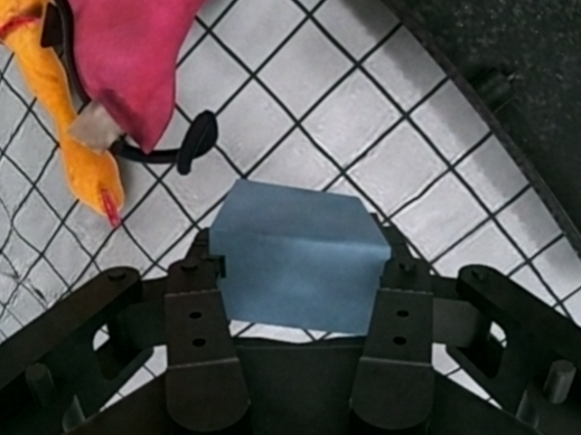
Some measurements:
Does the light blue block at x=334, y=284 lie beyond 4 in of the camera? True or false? true
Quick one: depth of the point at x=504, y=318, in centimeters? 9.5 cm
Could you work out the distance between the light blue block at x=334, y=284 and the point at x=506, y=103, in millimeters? 161 mm
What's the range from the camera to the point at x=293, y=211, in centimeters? 14.7 cm
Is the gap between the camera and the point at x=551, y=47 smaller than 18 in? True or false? true
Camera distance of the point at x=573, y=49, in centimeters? 20.3 cm
